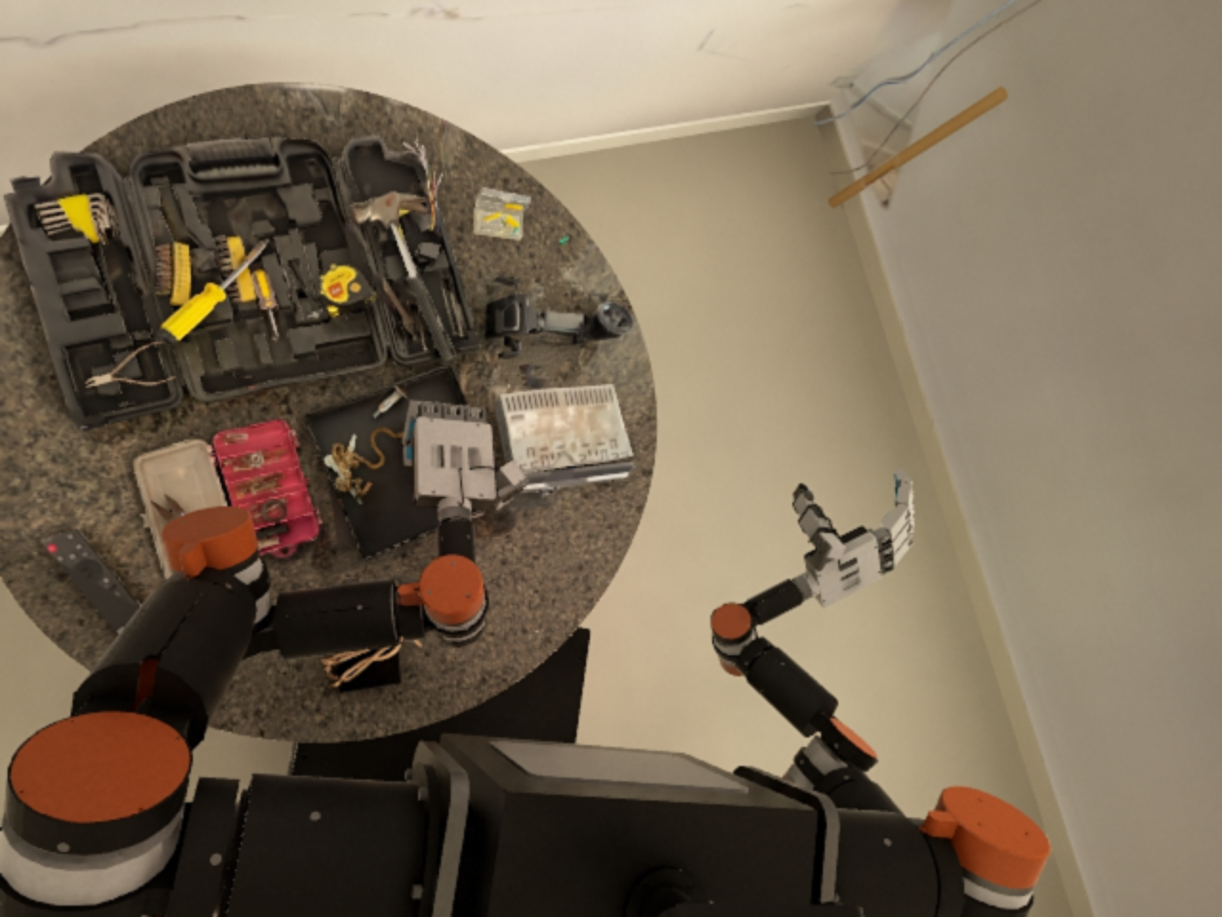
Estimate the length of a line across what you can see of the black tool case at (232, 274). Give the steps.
Physical span ≈ 35.3 cm
Endpoints: (206, 141), (257, 393)
Span in the image = √((257 − 206)² + (393 − 141)²) = 257 px
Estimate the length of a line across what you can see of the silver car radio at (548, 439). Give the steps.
Physical span ≈ 19.4 cm
Endpoints: (502, 449), (624, 424)
Span in the image = √((624 − 502)² + (449 − 424)²) = 125 px
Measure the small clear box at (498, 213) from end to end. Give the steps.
Physical span ≈ 8.0 cm
Endpoints: (473, 209), (522, 218)
Span in the image = √((522 − 473)² + (218 − 209)²) = 50 px
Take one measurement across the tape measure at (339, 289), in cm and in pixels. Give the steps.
Physical span ≈ 8.1 cm
Endpoints: (313, 301), (364, 279)
Span in the image = √((364 − 313)² + (301 − 279)²) = 56 px
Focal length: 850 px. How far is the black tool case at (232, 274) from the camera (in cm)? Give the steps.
Depth = focal length × physical span ÷ span in the image = 850 × 35.3 ÷ 257 = 116.8 cm
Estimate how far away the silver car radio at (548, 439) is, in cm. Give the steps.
Depth = focal length × physical span ÷ span in the image = 850 × 19.4 ÷ 125 = 131.9 cm
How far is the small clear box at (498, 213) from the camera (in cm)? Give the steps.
Depth = focal length × physical span ÷ span in the image = 850 × 8.0 ÷ 50 = 136.0 cm
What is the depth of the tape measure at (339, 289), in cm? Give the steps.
Depth = focal length × physical span ÷ span in the image = 850 × 8.1 ÷ 56 = 122.9 cm
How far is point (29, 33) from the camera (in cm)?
118.9
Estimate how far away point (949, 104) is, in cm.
215.8
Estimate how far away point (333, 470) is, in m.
1.22
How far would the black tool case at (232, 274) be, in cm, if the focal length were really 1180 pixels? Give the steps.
Depth = focal length × physical span ÷ span in the image = 1180 × 35.3 ÷ 257 = 162.1 cm
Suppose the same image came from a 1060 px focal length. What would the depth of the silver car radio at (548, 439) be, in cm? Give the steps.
Depth = focal length × physical span ÷ span in the image = 1060 × 19.4 ÷ 125 = 164.5 cm
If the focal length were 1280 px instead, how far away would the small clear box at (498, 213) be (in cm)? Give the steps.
Depth = focal length × physical span ÷ span in the image = 1280 × 8.0 ÷ 50 = 204.8 cm
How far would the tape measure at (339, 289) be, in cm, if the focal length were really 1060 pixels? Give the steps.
Depth = focal length × physical span ÷ span in the image = 1060 × 8.1 ÷ 56 = 153.3 cm
